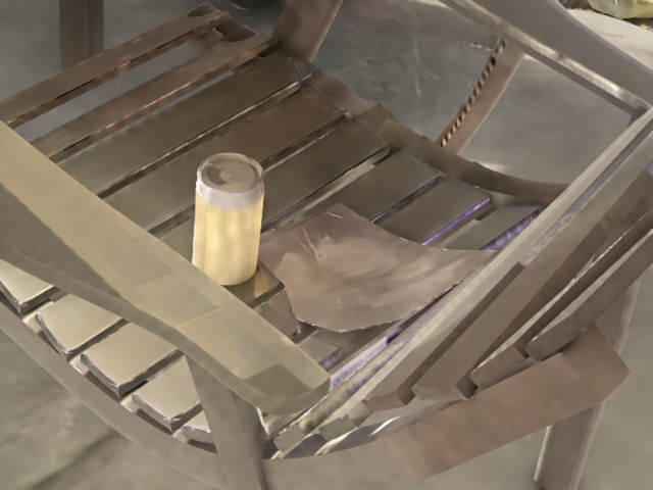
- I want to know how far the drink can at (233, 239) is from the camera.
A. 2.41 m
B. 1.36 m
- B
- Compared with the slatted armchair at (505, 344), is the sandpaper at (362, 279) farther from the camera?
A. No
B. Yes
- B
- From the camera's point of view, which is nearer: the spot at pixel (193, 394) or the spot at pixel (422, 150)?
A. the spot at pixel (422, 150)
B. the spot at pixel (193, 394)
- B
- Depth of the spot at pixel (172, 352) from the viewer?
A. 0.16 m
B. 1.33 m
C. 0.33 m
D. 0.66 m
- B
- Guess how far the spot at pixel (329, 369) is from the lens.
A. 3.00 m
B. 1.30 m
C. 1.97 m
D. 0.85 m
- B
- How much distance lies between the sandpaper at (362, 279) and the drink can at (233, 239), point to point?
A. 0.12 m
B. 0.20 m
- A
